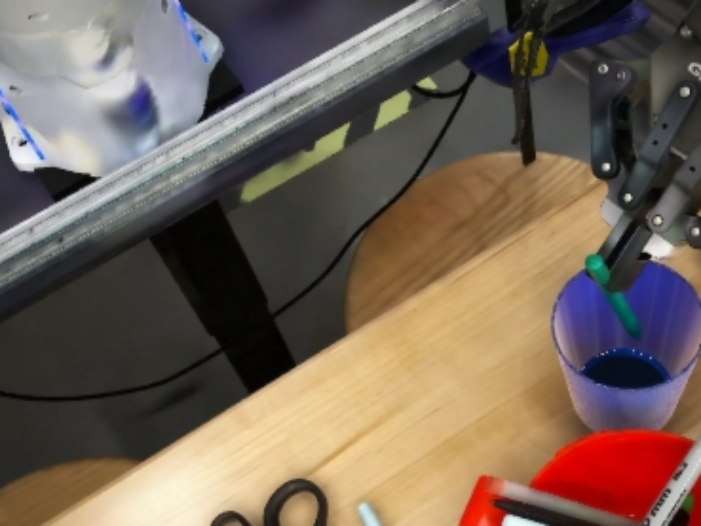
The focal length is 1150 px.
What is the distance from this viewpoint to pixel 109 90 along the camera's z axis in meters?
0.83

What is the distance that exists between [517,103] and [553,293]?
0.642 ft

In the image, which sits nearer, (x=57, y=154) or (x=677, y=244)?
(x=677, y=244)

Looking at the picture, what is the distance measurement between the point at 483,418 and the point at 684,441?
0.482ft

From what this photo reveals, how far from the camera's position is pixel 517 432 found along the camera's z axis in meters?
0.69

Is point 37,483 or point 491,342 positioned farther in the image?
point 37,483

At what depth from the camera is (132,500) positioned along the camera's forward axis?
71.4cm

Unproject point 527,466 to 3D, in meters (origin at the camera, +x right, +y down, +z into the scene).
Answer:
(0.104, 0.120, 0.678)

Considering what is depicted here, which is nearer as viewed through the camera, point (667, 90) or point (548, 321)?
point (667, 90)

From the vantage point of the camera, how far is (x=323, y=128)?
3.015ft

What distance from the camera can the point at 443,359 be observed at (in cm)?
72.3

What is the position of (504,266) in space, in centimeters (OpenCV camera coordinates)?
(10.1, 0.3, 74.9)

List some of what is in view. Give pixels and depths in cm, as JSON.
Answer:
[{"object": "black capped marker", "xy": [682, 487], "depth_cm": 56.7}, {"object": "green writing utensil", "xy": [599, 272], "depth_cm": 54.1}]

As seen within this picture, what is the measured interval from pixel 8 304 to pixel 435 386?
1.150 ft

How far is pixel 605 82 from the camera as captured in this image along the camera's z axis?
1.806ft

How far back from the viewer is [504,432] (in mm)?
691

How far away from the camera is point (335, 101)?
905mm

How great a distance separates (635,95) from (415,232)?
0.60 metres
